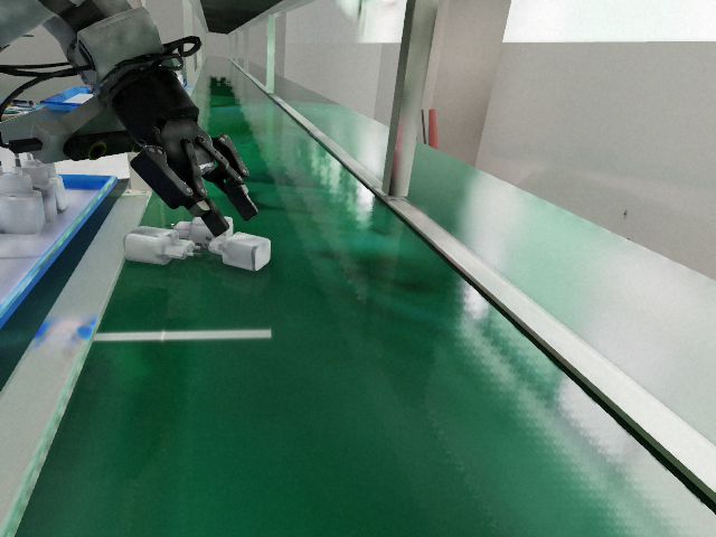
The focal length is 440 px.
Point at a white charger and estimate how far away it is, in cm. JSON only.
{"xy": [236, 247], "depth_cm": 48.5}
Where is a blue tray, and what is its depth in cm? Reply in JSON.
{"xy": [6, 309], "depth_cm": 32.6}
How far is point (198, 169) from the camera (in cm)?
45.3
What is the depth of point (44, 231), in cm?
50.4
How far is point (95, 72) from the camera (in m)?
0.409
